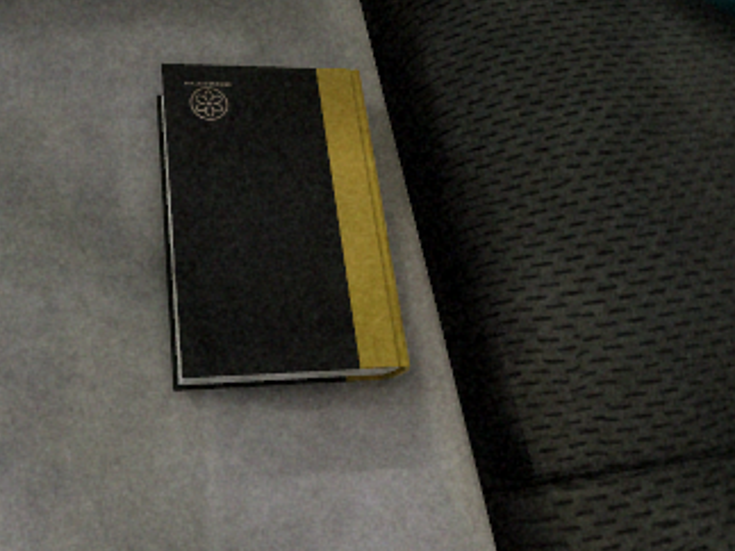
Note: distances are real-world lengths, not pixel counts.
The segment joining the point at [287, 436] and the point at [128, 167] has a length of 0.237 metres.
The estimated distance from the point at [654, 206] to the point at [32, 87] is 0.571 metres.
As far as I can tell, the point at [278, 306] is 0.516 metres from the camera.
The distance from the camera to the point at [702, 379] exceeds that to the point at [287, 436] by 0.210 metres.
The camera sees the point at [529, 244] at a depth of 0.716 metres.
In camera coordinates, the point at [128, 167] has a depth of 0.564 metres.
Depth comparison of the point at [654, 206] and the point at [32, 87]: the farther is the point at [654, 206].
